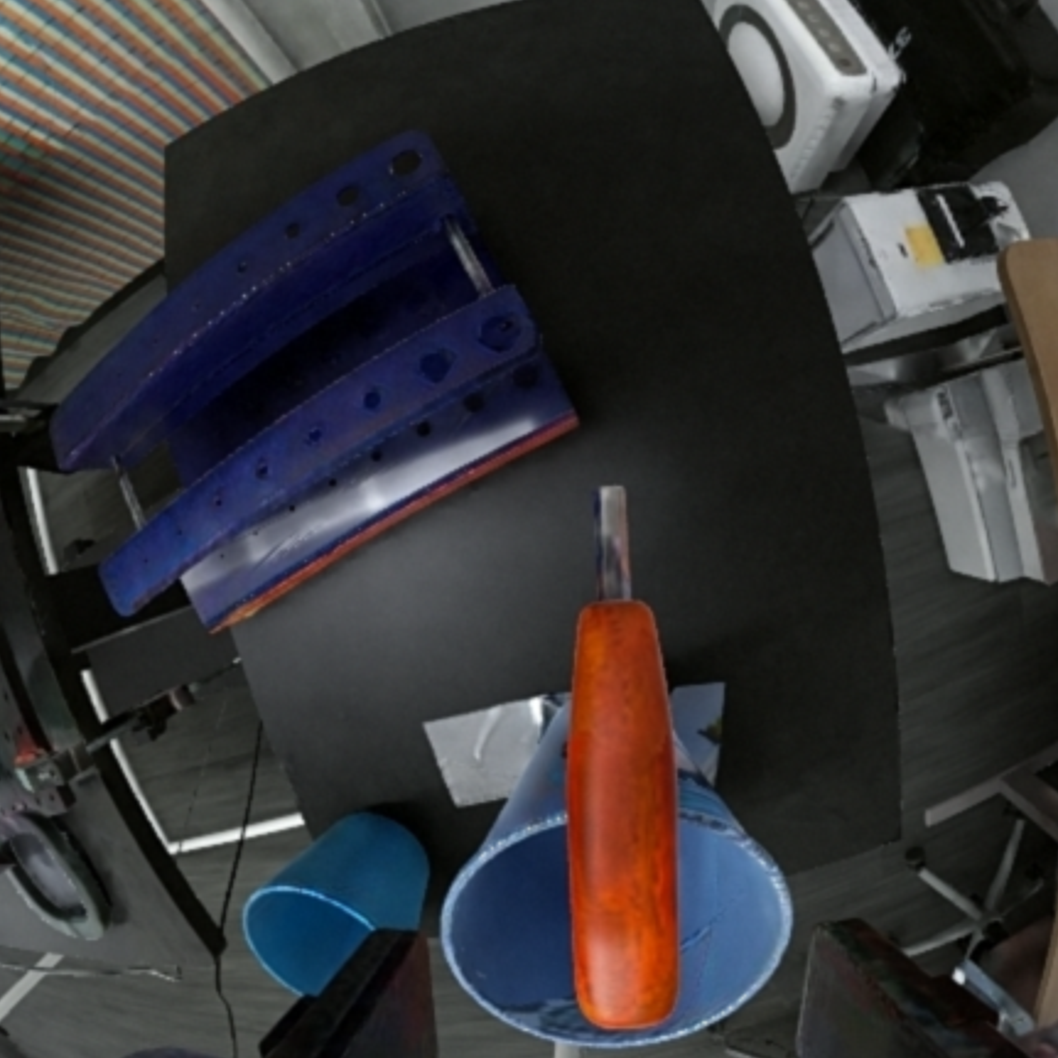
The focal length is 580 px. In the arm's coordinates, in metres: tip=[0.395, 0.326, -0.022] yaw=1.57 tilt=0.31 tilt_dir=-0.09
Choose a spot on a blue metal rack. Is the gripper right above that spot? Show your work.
Blue metal rack: at (339, 440)
Spot straight below the gripper: (618, 872)
Error right in the picture: about -0.081 m
Error up in the picture: about 0.074 m
Picture right, in the arm's axes = (cos(yaw), sin(yaw)) = (cos(1.57), sin(1.57)) = (0.001, 1.000)
Picture up, in the arm's axes = (-sin(yaw), cos(yaw)) = (-1.000, 0.001)
Move = error right * picture right + error up * picture up = -0.081 * (0.001, 1.000) + 0.074 * (-1.000, 0.001) = (-0.074, -0.081) m
New position = tip + move = (0.395, 0.326) + (-0.074, -0.081) = (0.321, 0.245) m
Length of the move = sqrt((-0.074)^2 + (-0.081)^2) = 0.110 m
Lined up (within 0.02 m)? 0.110 >= 0.02, so no
